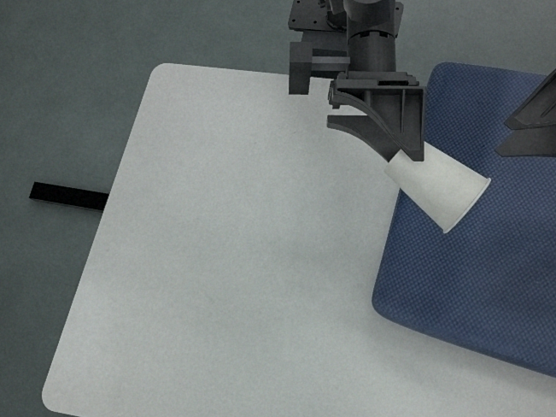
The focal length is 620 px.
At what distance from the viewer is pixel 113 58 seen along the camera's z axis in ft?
6.765

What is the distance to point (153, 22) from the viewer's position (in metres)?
2.078

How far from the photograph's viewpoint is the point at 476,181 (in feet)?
2.204

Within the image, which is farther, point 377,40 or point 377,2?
point 377,40

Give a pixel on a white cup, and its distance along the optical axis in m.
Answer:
(453, 182), 0.669 m

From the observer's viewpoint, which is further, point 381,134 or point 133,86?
point 133,86

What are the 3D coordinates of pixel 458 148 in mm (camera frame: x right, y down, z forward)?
(268, -90, 927)

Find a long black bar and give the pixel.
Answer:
[40,196]

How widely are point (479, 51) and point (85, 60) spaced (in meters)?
1.268

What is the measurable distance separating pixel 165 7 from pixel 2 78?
2.034 feet

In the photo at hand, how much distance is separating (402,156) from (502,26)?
1351mm

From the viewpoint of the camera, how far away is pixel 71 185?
1.939 m

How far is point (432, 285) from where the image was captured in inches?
34.30

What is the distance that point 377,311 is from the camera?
2.916 feet

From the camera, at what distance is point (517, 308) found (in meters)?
0.841

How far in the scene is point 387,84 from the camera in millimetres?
727

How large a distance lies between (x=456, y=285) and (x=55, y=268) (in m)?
1.352

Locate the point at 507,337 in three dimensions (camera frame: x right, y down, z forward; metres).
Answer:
(0.304, 0.171, 0.832)

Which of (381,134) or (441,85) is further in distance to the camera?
(441,85)
